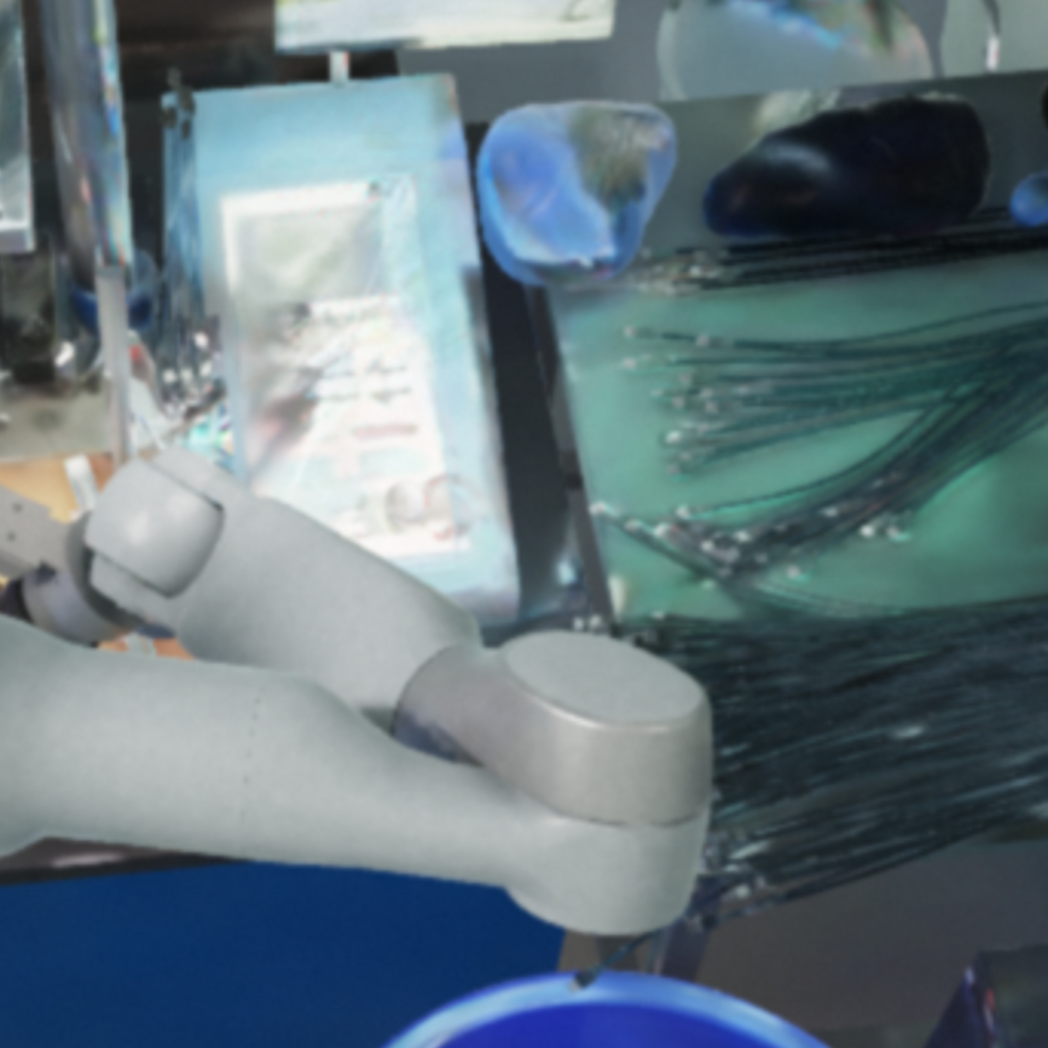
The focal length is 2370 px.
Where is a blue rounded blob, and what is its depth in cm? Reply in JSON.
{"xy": [554, 166], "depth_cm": 183.2}
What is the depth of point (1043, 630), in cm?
166.3
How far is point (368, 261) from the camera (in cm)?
179.3
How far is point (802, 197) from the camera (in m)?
1.895
